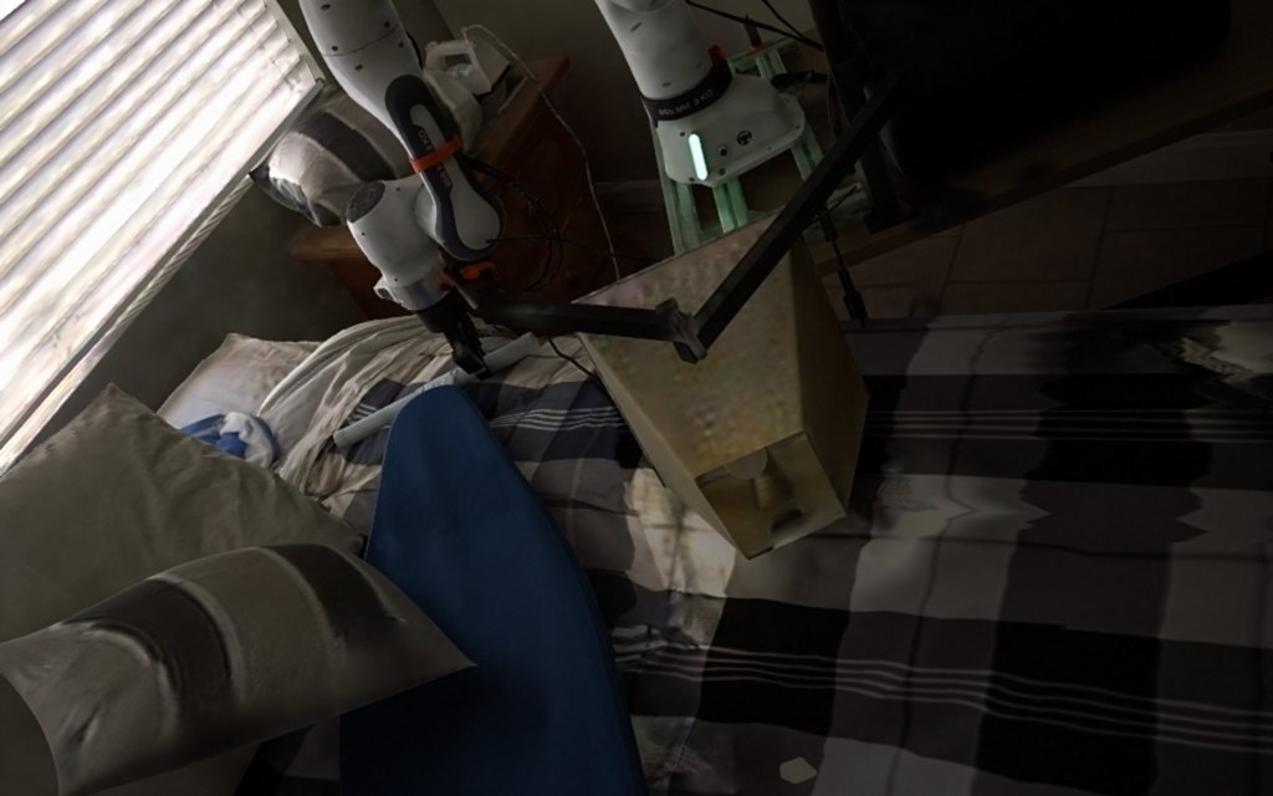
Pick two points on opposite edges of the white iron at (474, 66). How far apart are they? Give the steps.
True size ≈ 16.7 cm
Edge pixels: (440, 42), (499, 85)
Apparent size = √((499 - 440)² + (85 - 42)²) = 73 px
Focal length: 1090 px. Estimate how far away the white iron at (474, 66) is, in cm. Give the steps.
Distance from the camera = focal length × true size / apparent size = 1090 × 16.7 / 73 = 249.4 cm
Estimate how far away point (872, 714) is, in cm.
113.2
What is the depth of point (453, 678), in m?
1.245
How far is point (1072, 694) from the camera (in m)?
1.049
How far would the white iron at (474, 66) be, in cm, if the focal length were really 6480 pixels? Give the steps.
Distance from the camera = focal length × true size / apparent size = 6480 × 16.7 / 73 = 1482.4 cm
